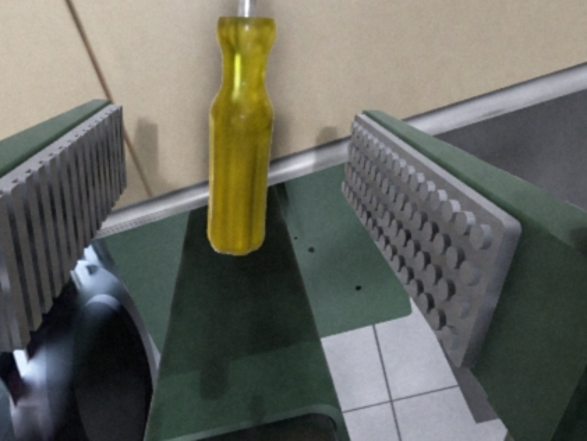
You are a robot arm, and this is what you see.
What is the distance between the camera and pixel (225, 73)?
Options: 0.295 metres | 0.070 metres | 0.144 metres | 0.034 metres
0.144 metres

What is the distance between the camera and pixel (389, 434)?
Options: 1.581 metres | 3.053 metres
1.581 metres

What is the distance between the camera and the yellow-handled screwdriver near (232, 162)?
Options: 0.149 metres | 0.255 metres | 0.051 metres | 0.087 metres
0.149 metres

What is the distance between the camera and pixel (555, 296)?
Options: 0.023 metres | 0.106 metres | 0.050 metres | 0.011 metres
0.050 metres

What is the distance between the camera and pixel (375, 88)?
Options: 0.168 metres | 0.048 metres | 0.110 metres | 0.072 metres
0.168 metres

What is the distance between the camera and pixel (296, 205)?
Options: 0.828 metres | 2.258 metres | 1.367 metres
0.828 metres

